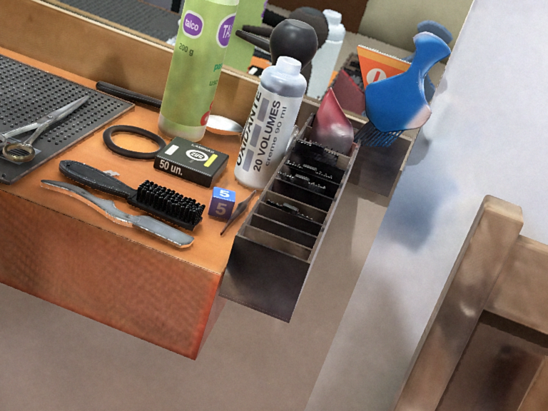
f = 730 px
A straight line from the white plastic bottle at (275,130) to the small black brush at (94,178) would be 18.0 centimeters long.
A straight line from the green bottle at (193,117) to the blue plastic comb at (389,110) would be 21.0 centimeters long.
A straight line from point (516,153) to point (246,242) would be 38.4 centimeters long.
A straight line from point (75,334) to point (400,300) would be 48.6 centimeters long.
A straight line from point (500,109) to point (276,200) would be 30.2 centimeters long.
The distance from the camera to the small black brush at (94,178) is 65.7 centimeters.
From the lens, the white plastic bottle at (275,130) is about 71.4 centimeters away.
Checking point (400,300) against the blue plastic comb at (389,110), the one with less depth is the blue plastic comb at (389,110).
